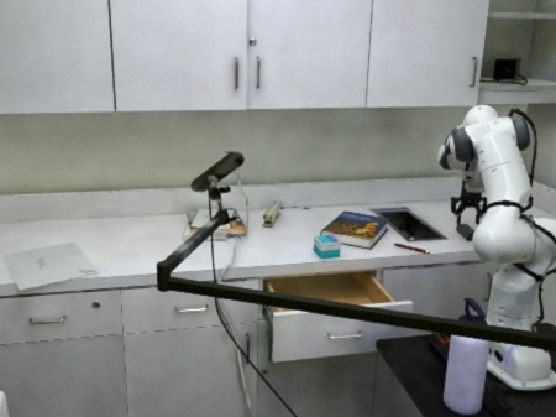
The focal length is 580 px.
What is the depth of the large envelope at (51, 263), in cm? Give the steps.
Physical size ≈ 23.2 cm
Opposite edges: (11, 272), (84, 256)
Apparent size = √((84 - 11)² + (272 - 256)²) = 75 px
Distance = focal length × physical size / apparent size = 580 × 23.2 / 75 = 179.4 cm
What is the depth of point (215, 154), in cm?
239.4
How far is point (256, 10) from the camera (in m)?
1.946
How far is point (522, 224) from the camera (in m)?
1.432
